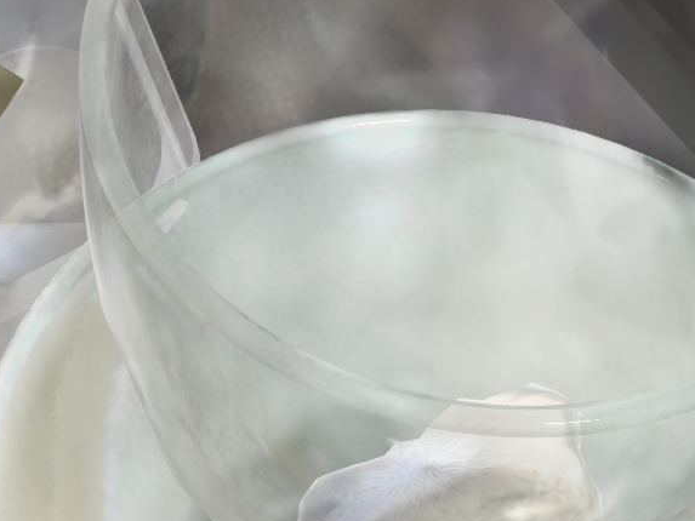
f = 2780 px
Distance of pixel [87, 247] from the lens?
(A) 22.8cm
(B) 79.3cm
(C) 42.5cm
C

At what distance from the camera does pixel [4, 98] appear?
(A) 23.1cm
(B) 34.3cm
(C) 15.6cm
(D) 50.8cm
D

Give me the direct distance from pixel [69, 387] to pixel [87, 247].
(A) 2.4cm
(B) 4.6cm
A

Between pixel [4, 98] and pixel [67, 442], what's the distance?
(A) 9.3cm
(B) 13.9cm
A

